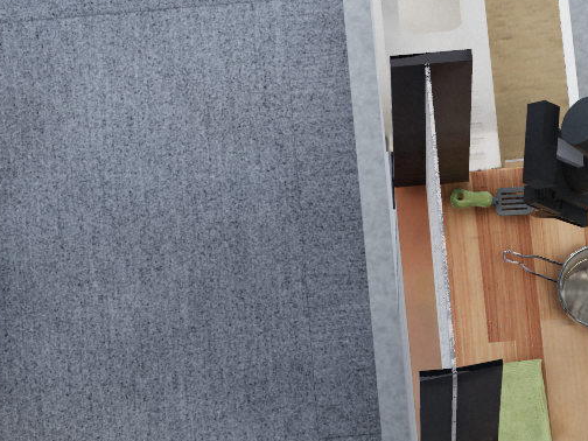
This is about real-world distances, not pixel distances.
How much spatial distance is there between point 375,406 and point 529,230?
0.596m

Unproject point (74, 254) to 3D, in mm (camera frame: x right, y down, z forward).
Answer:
(-285, 45, 4716)

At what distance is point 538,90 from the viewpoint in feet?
14.081

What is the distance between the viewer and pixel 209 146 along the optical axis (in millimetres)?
4753

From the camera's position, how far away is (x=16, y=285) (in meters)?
4.707

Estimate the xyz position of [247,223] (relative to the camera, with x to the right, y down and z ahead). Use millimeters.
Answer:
(-60, 4, 4720)

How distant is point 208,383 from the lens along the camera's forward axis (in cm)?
466.0

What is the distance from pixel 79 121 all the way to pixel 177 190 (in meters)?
0.161

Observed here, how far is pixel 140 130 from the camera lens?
476.3 cm

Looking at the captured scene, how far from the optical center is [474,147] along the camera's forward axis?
4.147 meters

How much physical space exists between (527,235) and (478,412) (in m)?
0.367

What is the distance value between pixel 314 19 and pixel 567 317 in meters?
0.854

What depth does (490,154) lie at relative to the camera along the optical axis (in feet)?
13.596

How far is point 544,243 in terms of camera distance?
13.489 ft
